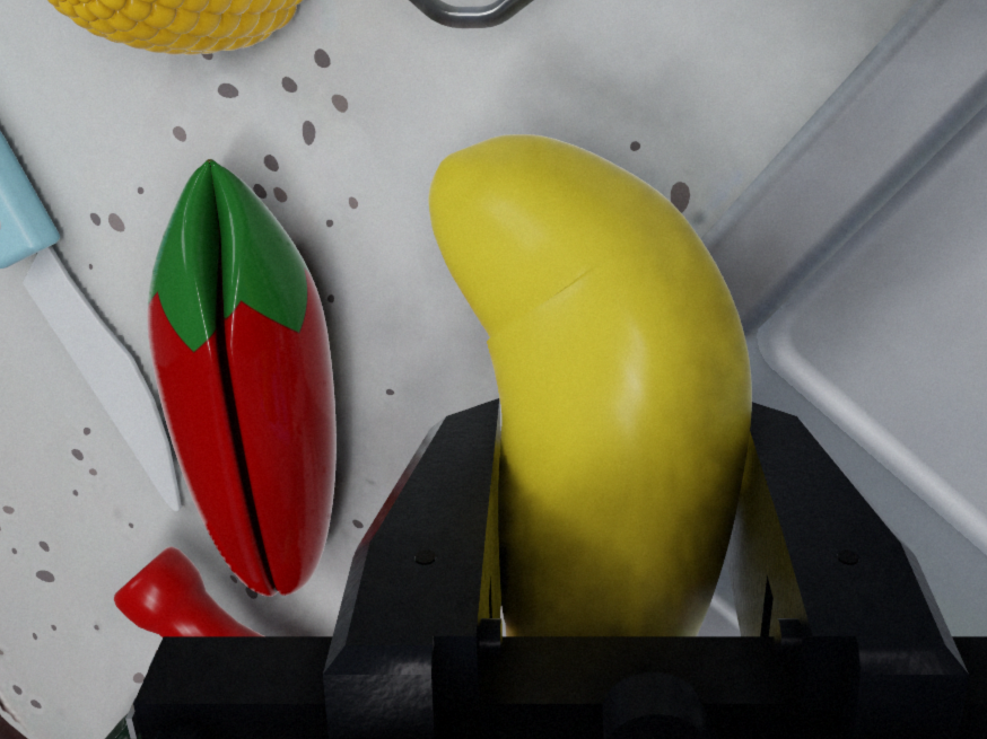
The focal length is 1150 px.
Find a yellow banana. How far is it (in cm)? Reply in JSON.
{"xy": [625, 394], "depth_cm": 12.6}
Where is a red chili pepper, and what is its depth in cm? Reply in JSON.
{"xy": [216, 358], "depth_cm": 18.7}
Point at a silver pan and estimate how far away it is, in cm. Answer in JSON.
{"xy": [515, 5], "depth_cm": 14.9}
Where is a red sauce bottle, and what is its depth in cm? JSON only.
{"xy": [176, 591], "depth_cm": 23.0}
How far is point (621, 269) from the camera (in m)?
0.126
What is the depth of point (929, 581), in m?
0.243
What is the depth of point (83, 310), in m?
0.230
